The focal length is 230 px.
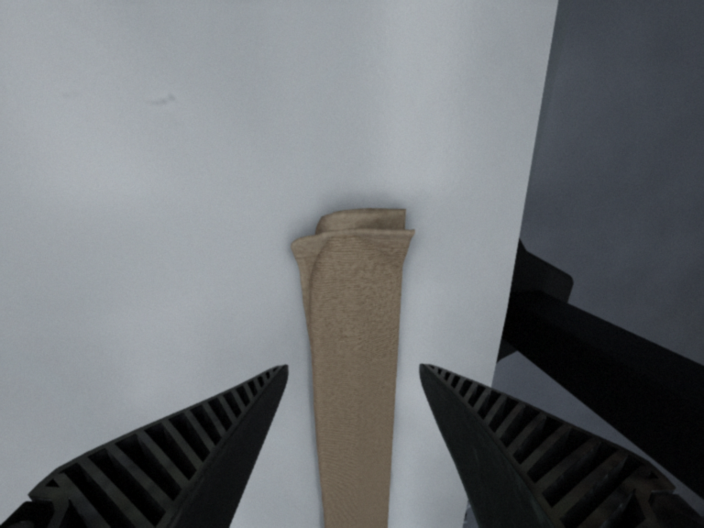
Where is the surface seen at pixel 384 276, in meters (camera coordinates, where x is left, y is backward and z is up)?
(-0.028, -0.199, -0.011)

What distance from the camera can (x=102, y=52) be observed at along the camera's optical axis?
13.8cm

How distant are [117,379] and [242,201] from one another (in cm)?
19.4

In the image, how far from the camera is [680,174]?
114.5cm

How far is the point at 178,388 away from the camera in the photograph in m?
0.216

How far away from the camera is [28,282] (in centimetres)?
16.9

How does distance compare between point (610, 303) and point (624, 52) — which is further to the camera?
point (610, 303)

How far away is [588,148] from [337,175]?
56.28 inches

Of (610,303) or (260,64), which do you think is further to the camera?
(610,303)

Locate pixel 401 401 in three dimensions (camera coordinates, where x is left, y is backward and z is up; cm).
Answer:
(-5.7, -26.8, -15.9)

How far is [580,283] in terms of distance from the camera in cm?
127.7

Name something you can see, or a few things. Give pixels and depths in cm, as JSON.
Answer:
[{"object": "long brown towel", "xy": [357, 425], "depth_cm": 24.1}]

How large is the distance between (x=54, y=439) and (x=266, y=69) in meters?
0.365

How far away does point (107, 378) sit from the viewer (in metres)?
0.202

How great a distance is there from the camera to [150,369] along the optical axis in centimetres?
20.6

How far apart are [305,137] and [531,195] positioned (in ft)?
4.117

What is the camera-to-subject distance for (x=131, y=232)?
0.557ft

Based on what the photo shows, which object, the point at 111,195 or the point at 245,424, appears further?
the point at 111,195
